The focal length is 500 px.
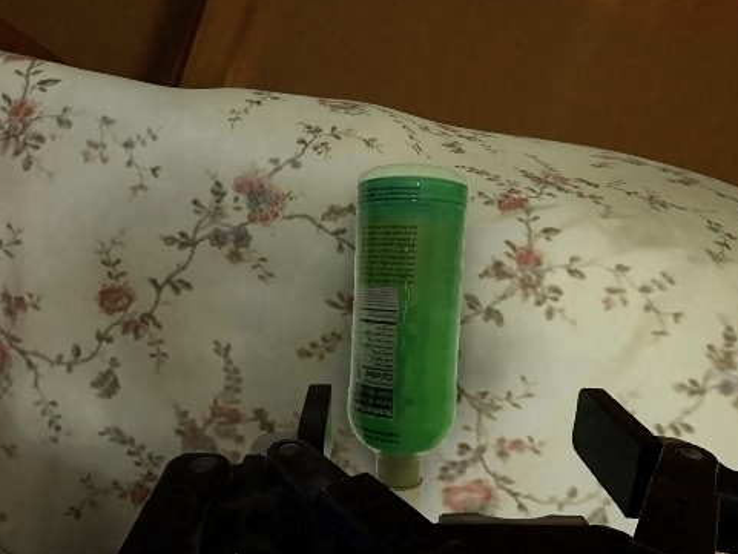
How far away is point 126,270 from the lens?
1.094ft

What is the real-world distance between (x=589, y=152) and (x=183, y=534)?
492mm

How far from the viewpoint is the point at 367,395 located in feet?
0.91

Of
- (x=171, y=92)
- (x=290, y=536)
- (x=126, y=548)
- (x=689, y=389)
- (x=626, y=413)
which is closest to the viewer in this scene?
(x=126, y=548)

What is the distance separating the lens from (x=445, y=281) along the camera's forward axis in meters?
0.28

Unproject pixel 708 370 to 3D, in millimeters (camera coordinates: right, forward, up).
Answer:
(224, 327, -63)

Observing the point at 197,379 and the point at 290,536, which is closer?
the point at 290,536

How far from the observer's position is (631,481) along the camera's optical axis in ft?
0.41

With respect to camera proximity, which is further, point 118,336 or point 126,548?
point 118,336

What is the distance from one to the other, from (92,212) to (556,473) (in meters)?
0.36

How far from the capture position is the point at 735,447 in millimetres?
319

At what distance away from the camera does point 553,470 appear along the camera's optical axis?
33.1cm

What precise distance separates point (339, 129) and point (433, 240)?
14.0cm

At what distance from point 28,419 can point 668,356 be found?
0.44 m

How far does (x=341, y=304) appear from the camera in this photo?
335 millimetres

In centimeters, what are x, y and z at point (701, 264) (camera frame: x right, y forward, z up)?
(23.6, 35.9, 0.8)

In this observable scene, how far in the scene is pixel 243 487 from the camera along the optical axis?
10.5 centimetres
